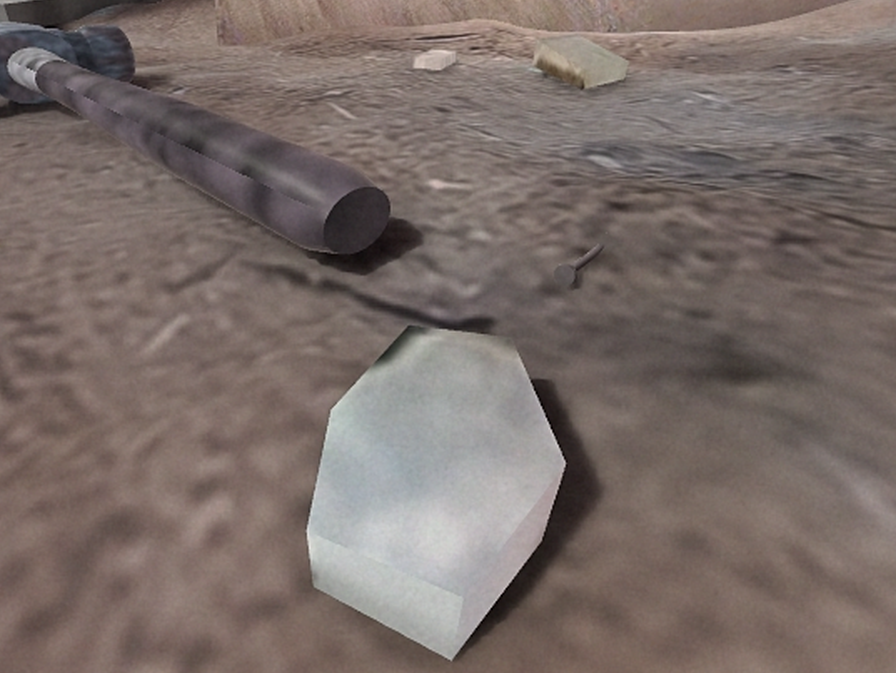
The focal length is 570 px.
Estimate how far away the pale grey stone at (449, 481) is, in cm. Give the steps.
Real size ≈ 3.3 cm
Edges: (329, 417), (543, 532)
Size in the image = √((543 − 329)² + (532 − 417)²) = 243 px
Distance = focal length × real size ÷ size in the image = 570 × 3.3 ÷ 243 = 7.7 cm
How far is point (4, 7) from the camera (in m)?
0.384
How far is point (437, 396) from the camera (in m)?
0.083
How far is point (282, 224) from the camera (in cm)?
13.7
